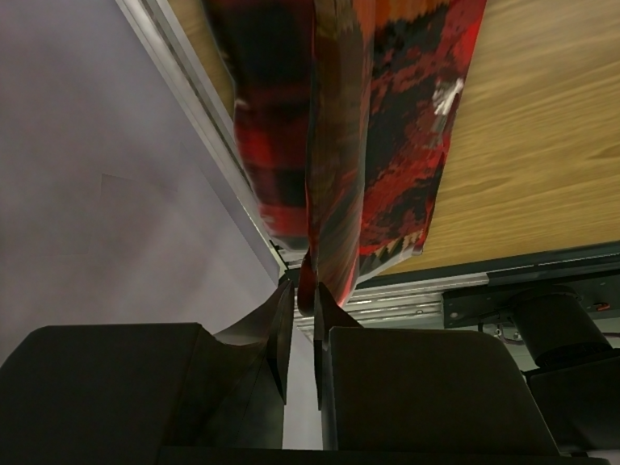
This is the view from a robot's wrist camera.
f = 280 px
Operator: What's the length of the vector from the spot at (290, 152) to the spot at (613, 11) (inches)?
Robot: Best guess: 7.4 in.
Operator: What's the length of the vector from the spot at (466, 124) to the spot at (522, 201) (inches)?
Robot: Best guess: 3.8 in.
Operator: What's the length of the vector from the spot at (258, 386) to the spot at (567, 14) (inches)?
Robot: Best guess: 8.7 in.
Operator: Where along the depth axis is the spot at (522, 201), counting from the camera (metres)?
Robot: I'd say 0.230 m.
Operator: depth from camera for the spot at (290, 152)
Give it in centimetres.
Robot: Depth: 19.9 cm.
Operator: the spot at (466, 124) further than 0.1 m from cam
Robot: yes
